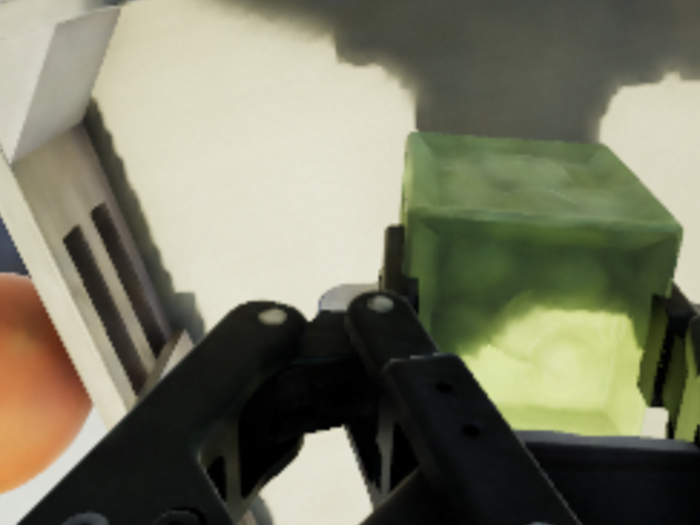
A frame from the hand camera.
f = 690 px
point (x=595, y=486) camera depth: 0.090m
nearer of point (x=279, y=397) and point (x=667, y=84): point (x=279, y=397)
point (x=451, y=170) distance from viewpoint: 0.161m
estimated depth of point (x=463, y=216): 0.132m
